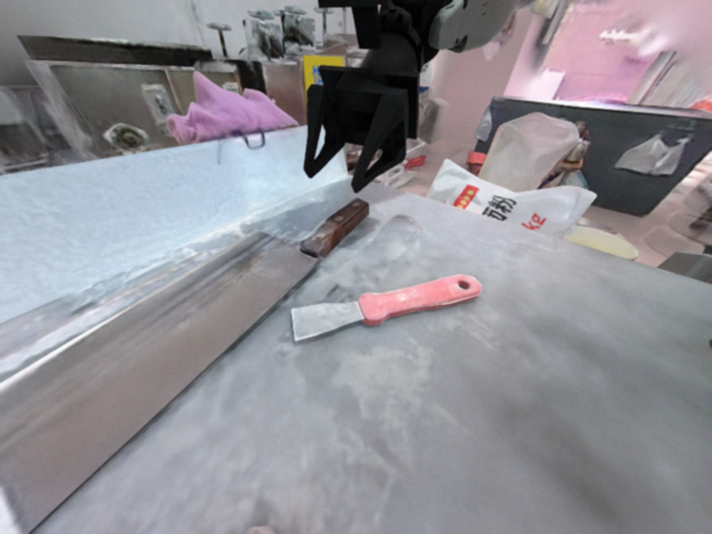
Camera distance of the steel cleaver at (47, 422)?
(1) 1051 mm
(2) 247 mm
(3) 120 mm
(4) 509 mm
3
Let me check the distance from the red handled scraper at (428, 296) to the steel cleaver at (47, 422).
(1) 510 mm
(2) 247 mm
2
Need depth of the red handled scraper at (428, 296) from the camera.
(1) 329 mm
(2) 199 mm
2
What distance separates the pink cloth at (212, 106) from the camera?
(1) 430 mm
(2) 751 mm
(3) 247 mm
3
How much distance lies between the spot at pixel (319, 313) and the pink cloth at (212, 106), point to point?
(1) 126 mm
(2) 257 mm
2
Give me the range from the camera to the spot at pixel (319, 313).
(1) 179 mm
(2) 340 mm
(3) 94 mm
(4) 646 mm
1
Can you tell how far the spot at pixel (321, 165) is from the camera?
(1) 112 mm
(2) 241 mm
2
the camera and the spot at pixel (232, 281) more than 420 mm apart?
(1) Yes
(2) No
2
